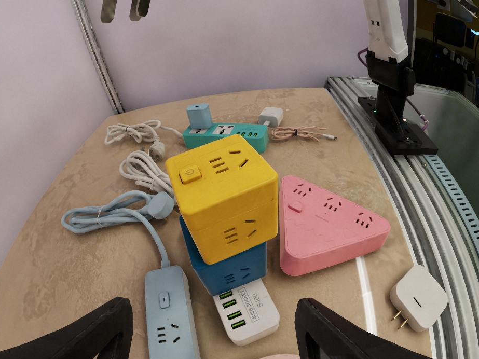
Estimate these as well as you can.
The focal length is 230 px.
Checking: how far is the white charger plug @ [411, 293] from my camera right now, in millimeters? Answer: 165 mm or so.
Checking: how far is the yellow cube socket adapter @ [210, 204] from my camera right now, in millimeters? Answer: 124 mm or so.
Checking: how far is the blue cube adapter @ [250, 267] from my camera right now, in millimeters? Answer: 187 mm or so.
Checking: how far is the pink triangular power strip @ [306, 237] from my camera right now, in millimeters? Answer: 213 mm or so.
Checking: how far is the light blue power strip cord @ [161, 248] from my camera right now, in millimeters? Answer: 274 mm or so.
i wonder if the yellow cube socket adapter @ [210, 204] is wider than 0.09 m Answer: no
